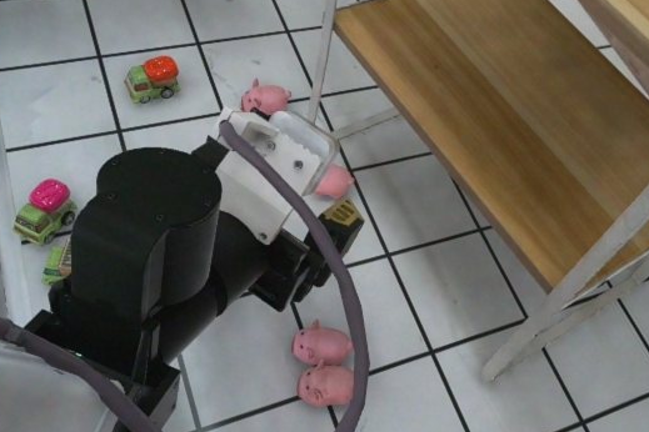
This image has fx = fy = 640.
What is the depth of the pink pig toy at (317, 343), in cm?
51.4
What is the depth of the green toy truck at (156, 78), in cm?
62.8
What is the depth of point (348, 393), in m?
0.50
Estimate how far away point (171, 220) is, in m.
0.29
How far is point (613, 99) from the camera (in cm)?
52.2
